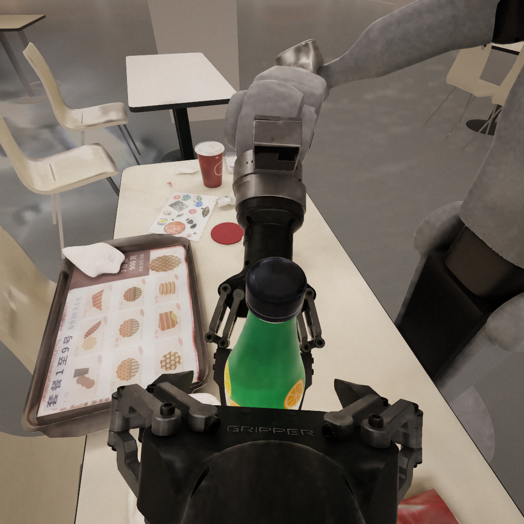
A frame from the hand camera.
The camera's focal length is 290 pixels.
what in-plane offset gets the end effector aligned with the brown food tray seen at (45, 424) in the wrist cam view
a: right 33.8 centimetres, down 15.4 centimetres
b: left 33.8 centimetres, up 15.4 centimetres
c: left 33.8 centimetres, down 15.4 centimetres
d: right 33.8 centimetres, up 15.4 centimetres
Answer: c
My fingers vs the spot at pixel (300, 101): how far apart, left to right?
a: right 3.8 centimetres
b: left 3.8 centimetres
Answer: a
How far away does the brown food tray seen at (45, 424) sit from the point where this was shot?
a: 98.6 centimetres
b: 44.9 centimetres
c: 216.7 centimetres
d: 476.4 centimetres
Answer: b
What planar nudge makes the fingers point straight at the spot at pixel (96, 409)?
a: left 26.8 centimetres, down 13.8 centimetres
b: right 26.8 centimetres, down 13.8 centimetres
c: left 26.8 centimetres, up 13.8 centimetres
d: right 26.8 centimetres, up 13.8 centimetres
Answer: a
Is the spot at pixel (137, 353) left or right of the robot hand?
a: left
b: right
Answer: a
How far in the gripper's pointing direction does the spot at pixel (300, 101) lie beyond the fingertips?
a: 8.0 centimetres
b: 3.2 centimetres
c: 5.1 centimetres
Answer: c
